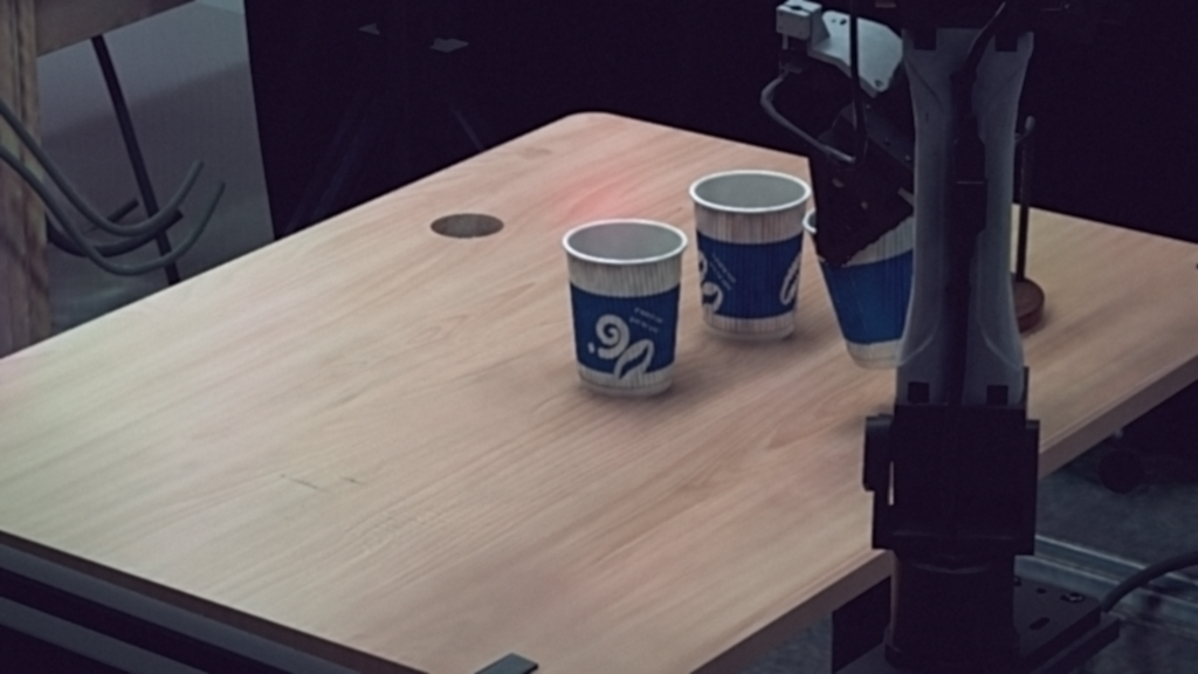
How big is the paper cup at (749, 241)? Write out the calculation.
True size ≈ 11.2 cm
Edges: (749, 170), (749, 342)
Size in pixels = 342 - 170 = 172 px
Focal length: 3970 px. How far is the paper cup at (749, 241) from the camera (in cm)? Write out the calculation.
Depth = focal length * true size / size in pixels = 3970 * 11.2 / 172 = 258.5 cm
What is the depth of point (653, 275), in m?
2.37
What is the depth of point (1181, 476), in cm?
375.0
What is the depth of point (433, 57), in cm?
378.0
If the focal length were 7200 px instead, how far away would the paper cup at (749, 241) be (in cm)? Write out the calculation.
Depth = focal length * true size / size in pixels = 7200 * 11.2 / 172 = 468.8 cm
